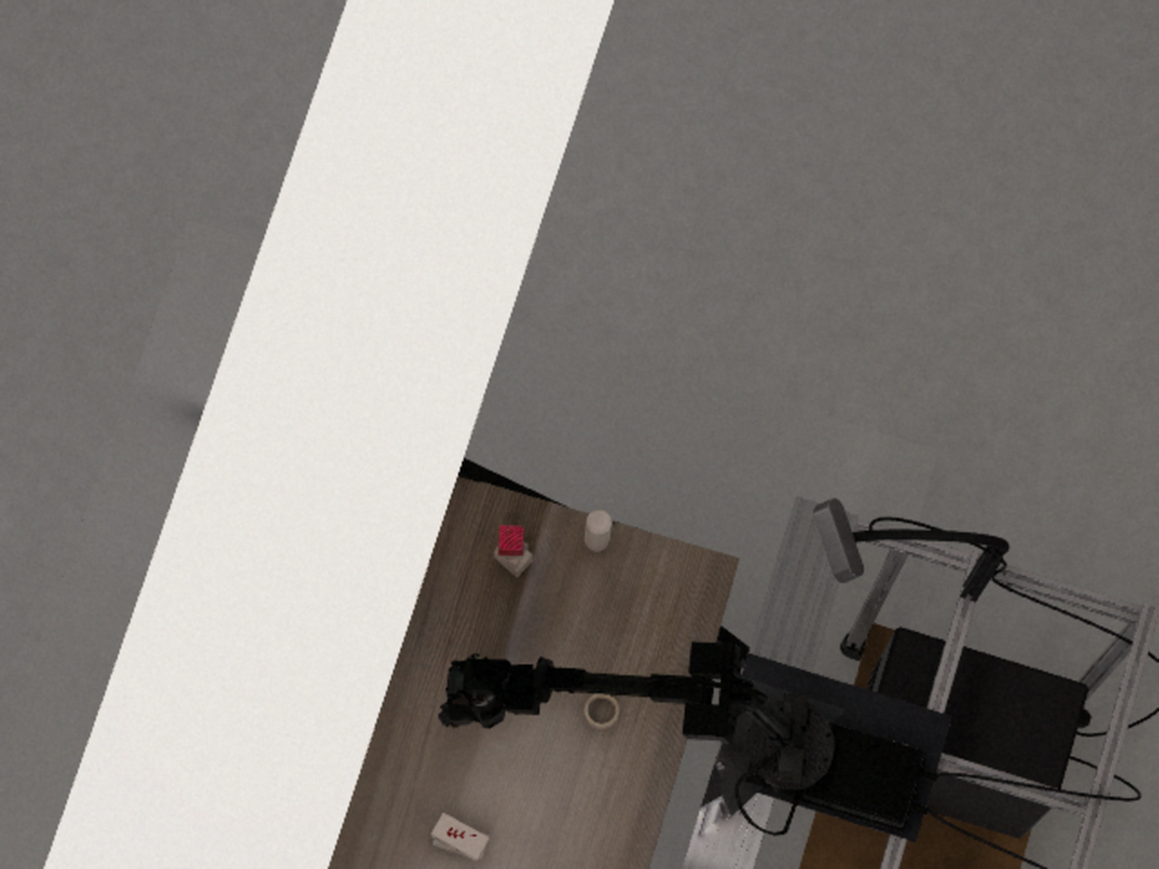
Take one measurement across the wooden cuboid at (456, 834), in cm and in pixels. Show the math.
True span ≈ 6.1 cm
Endpoints: (436, 823), (483, 849)
Apparent span = sqrt((483 - 436)^2 + (849 - 823)^2) = 54 px
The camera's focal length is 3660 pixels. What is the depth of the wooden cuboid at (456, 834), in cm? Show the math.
Distance = focal length * true span / apparent span = 3660 * 6.1 / 54 = 413.4 cm
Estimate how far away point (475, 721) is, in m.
4.089
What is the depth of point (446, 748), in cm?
425.1
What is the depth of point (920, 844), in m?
4.787
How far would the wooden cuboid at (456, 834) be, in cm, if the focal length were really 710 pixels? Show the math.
Distance = focal length * true span / apparent span = 710 * 6.1 / 54 = 80.2 cm
